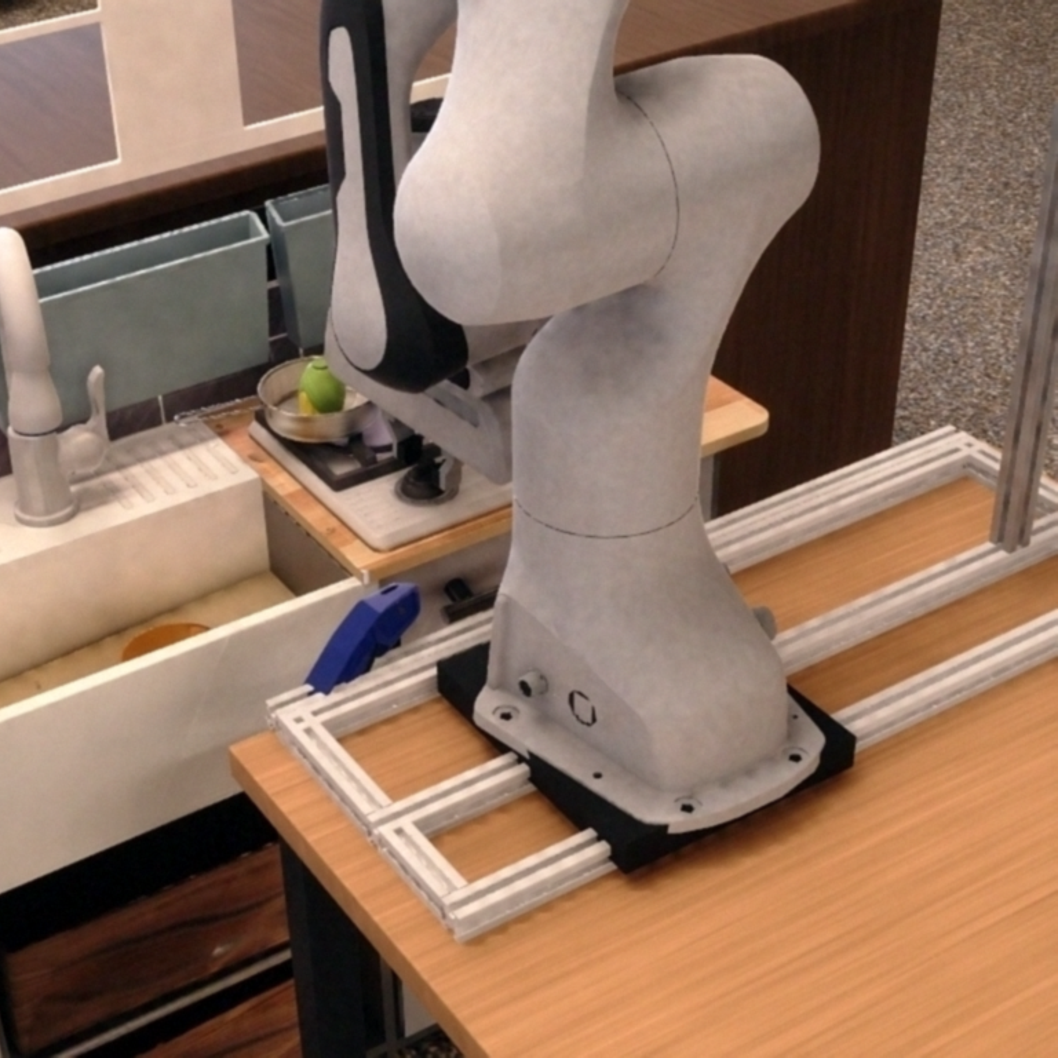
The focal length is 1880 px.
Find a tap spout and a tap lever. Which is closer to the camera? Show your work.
Tap spout: at (21, 292), depth ≈ 123.9 cm
Tap lever: at (79, 436), depth ≈ 142.8 cm
Depths: 123.9 < 142.8
Answer: tap spout
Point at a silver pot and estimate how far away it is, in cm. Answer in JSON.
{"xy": [328, 429], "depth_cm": 144.0}
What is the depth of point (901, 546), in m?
1.346
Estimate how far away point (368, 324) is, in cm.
114.6
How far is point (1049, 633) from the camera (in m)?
1.219
